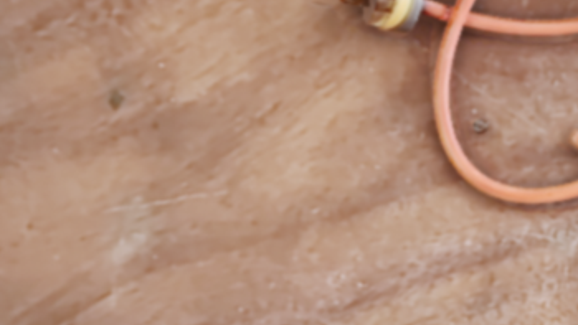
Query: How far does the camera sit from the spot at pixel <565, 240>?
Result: 140 cm
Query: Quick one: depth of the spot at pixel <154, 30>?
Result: 144 cm
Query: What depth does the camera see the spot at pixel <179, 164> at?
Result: 142 cm
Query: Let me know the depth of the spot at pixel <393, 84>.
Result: 142 cm
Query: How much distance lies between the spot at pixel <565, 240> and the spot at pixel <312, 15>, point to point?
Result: 17 cm
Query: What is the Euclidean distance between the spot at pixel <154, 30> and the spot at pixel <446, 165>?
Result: 17 cm
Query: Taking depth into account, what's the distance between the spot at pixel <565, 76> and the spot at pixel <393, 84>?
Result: 9 cm
